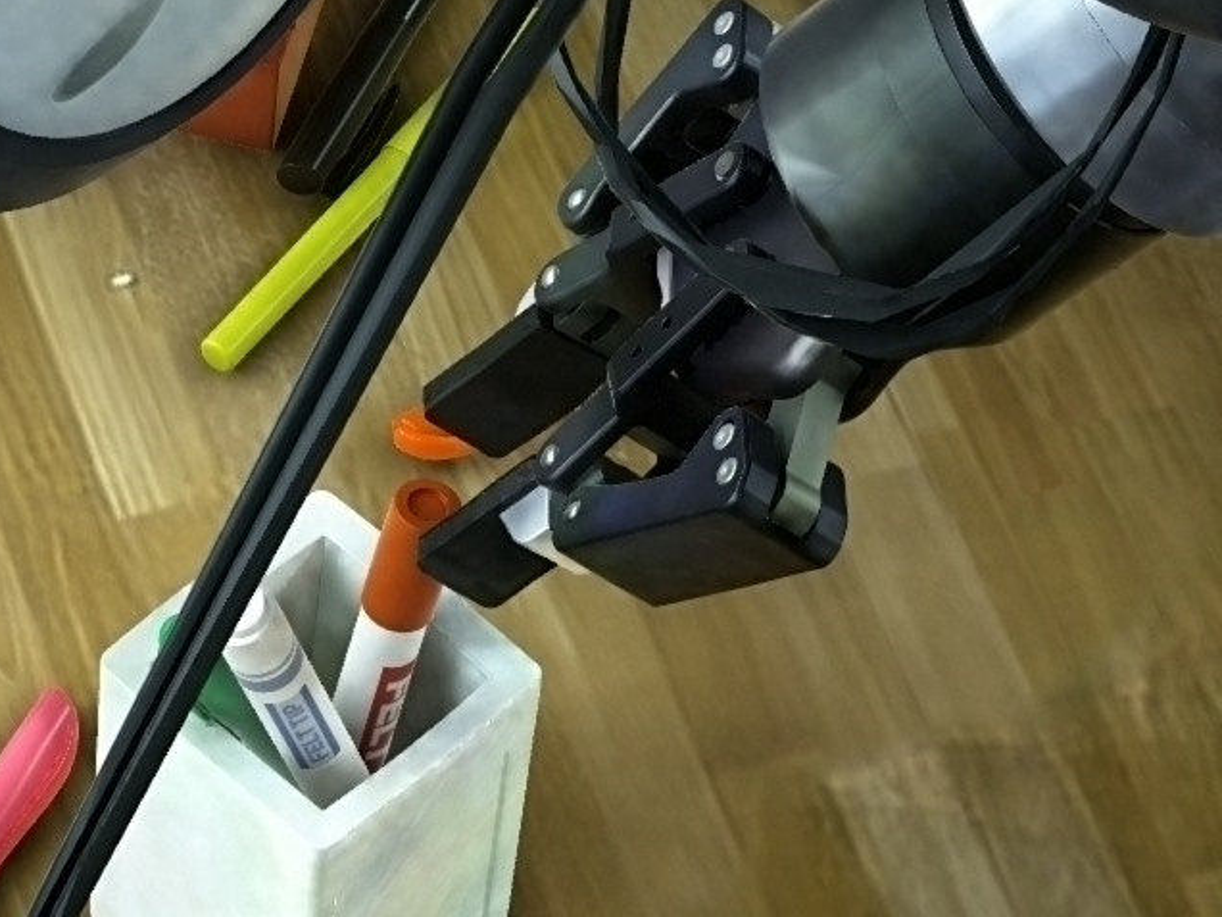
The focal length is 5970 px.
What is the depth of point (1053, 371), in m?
1.439
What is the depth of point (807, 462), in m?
1.131
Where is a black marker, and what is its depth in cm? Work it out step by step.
Position in the image: (333, 133)
Opposite edges: (333, 75), (391, 110)
Apparent size = √((391 − 333)² + (110 − 75)²) = 68 px
True size ≈ 1.7 cm
Distance from the camera = focal length × true size / apparent size = 5970 × 1.7 / 68 = 149.2 cm
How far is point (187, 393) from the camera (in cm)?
141.5
